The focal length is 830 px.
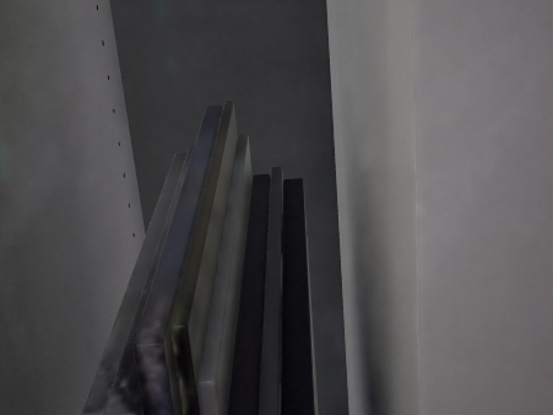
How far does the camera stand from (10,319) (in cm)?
47.5

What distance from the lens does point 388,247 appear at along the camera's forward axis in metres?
0.304

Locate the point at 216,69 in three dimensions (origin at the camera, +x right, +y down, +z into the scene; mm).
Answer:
(-58, -134, 801)

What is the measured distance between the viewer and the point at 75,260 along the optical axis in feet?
2.009

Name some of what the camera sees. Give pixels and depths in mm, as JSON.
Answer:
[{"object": "thin upright panel", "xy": [188, 321], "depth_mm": 323}]

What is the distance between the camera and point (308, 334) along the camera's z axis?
1.346 ft

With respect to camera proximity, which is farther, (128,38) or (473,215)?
(128,38)

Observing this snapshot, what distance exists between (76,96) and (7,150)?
16.4 cm

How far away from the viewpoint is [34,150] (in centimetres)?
53.6

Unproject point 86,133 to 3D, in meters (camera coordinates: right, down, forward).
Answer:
(-0.154, -0.060, 0.665)

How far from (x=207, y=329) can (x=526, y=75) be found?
20.5 centimetres

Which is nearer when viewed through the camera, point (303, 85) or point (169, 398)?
point (169, 398)

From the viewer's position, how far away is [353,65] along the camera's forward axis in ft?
1.413

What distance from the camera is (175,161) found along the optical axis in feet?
1.894

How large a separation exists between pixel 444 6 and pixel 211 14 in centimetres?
60.9

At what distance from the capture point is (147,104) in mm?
816

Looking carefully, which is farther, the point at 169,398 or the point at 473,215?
the point at 169,398

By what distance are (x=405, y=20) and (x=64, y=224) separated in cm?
42.8
